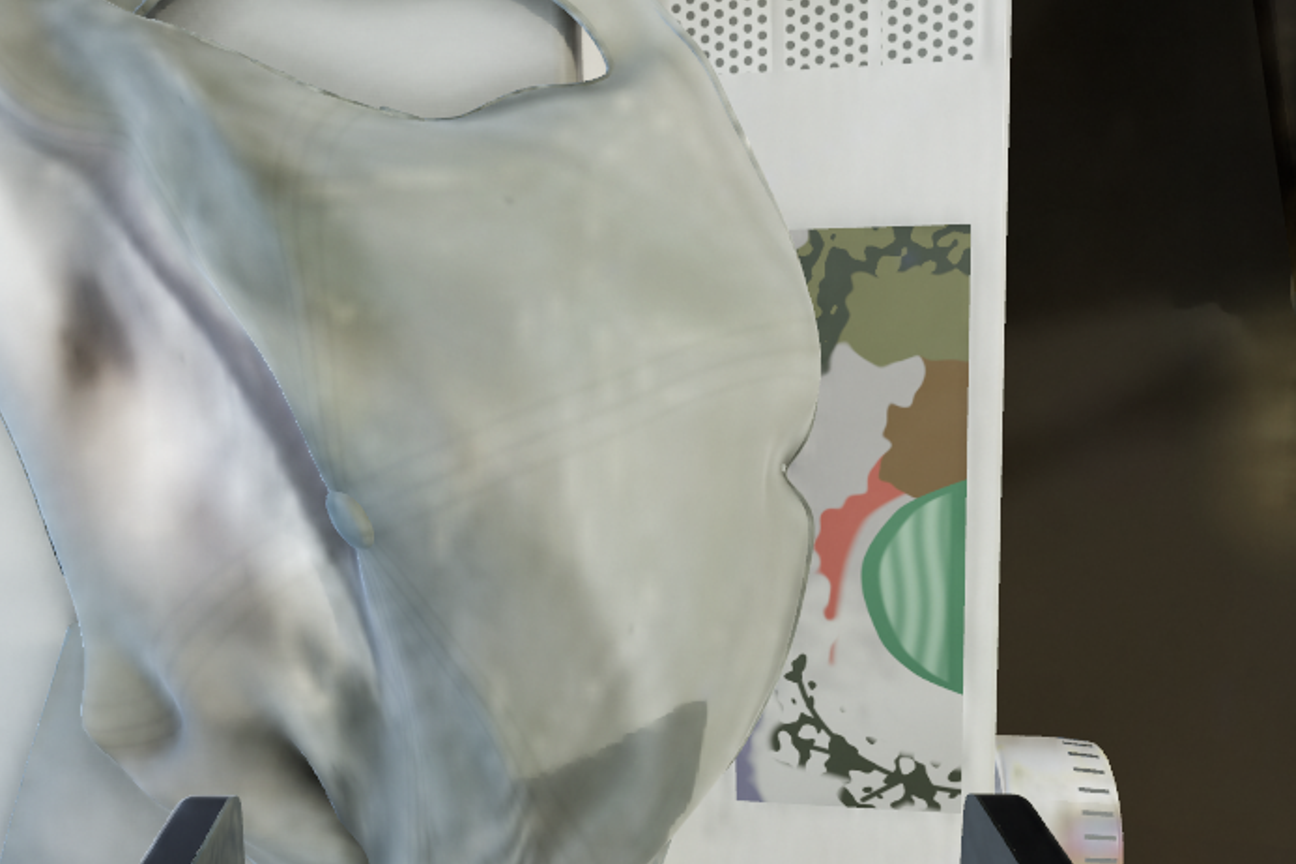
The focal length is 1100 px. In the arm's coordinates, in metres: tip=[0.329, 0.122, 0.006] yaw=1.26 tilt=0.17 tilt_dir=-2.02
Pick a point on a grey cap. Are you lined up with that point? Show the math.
Grey cap: at (446, 417)
Spot straight below the gripper: (624, 719)
Error right in the picture ≈ -0.022 m
Error up in the picture ≈ 0.050 m
Picture right, in the arm's axes = (cos(yaw), sin(yaw)) = (cos(1.26), sin(1.26)) = (0.306, 0.952)
Picture up, in the arm's axes = (-sin(yaw), cos(yaw)) = (-0.952, 0.306)
Move = error right × picture right + error up × picture up = -0.022 × (0.306, 0.952) + 0.050 × (-0.952, 0.306) = (-0.054, -0.006) m
Target = tip + move = (0.329, 0.122) + (-0.054, -0.006) = (0.275, 0.116) m
Length of the move = √((-0.054)² + (-0.006)²) = 0.054 m
Lined up (within 0.02 m)? 0.054 ≥ 0.02, so no
